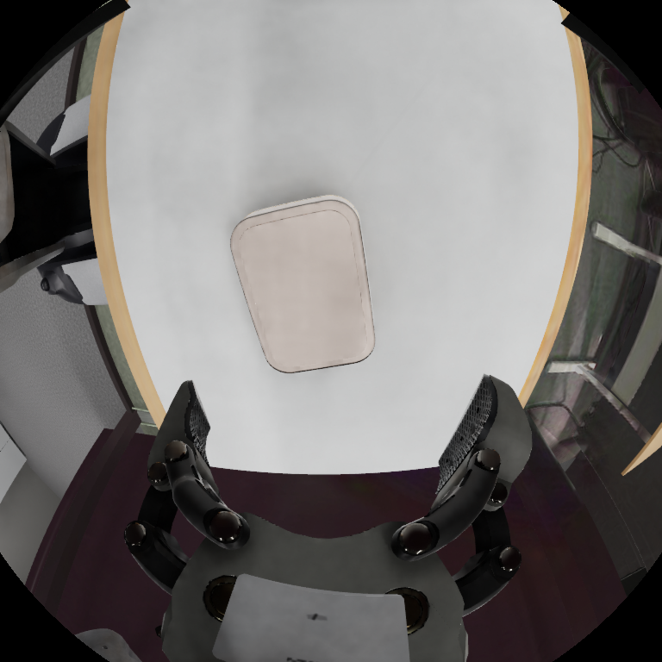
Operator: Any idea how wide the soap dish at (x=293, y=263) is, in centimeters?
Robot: 8.8 centimeters
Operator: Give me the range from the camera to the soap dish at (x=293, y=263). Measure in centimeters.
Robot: 17.8 centimeters
